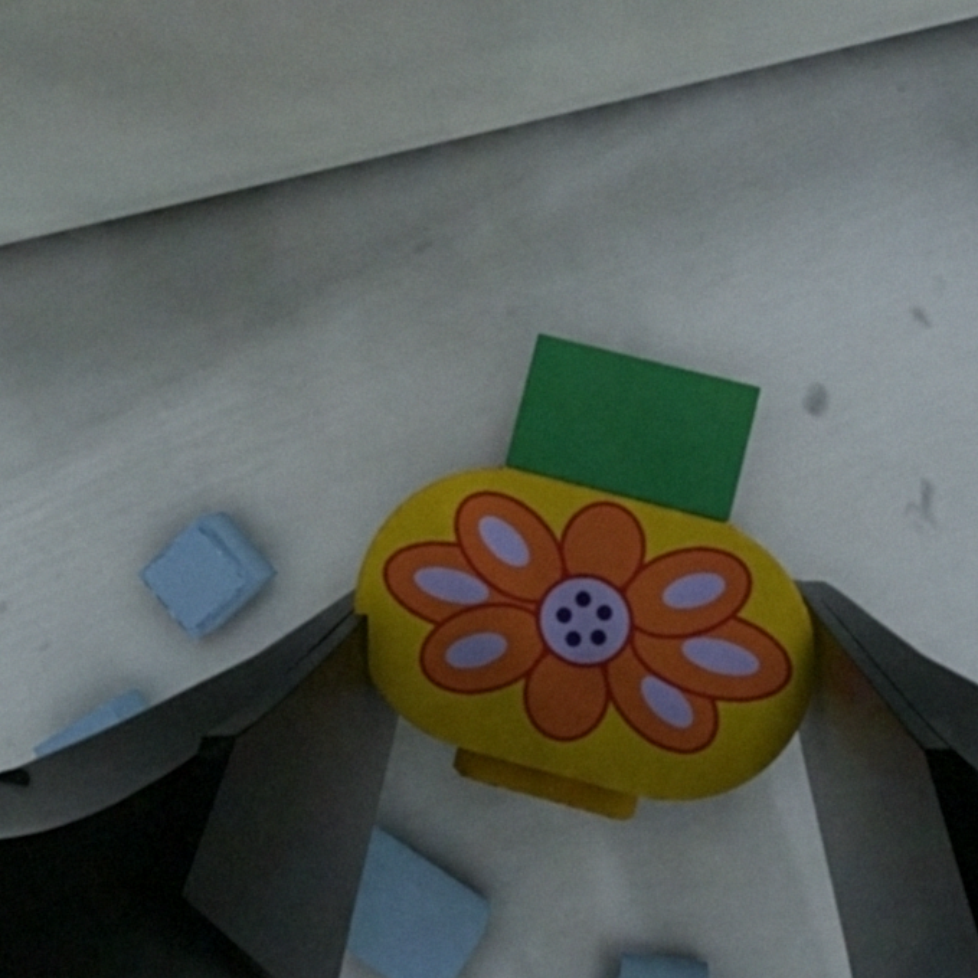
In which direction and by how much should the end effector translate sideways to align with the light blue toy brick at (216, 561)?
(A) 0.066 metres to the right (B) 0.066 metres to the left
(B) 0.066 metres to the left
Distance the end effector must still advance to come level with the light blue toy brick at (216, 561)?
0.013 metres
